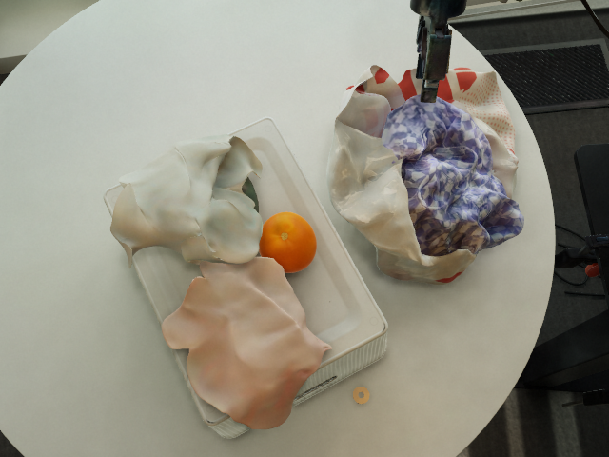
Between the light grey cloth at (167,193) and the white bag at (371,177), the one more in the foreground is the light grey cloth.
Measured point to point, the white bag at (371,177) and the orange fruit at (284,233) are 185 mm apart.
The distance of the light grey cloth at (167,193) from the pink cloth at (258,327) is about 197 mm.
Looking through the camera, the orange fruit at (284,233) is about 801 mm away.
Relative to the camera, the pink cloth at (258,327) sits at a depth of 767 mm.
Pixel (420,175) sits 894 mm from the camera.
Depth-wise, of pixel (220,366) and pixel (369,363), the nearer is pixel (220,366).
